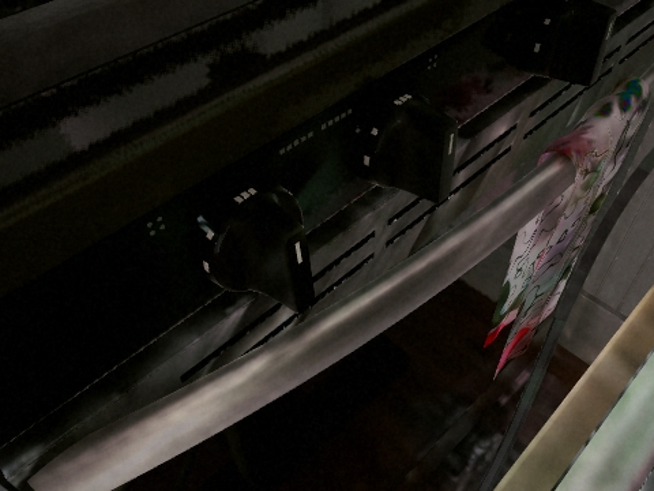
Measured in 3D, the distance from the patterned dish towel seen at (x=529, y=265) to the spot at pixel (x=530, y=228) is 7 centimeters.
Along the camera's viewing axis, the patterned dish towel seen at (x=529, y=265) is 51 centimeters out.
A string stretched from the spot at pixel (x=518, y=210) to the stove knob seen at (x=571, y=29) would measure 11 centimeters.
In this image, the depth of the spot at pixel (x=619, y=434) is roughly 13 centimeters.
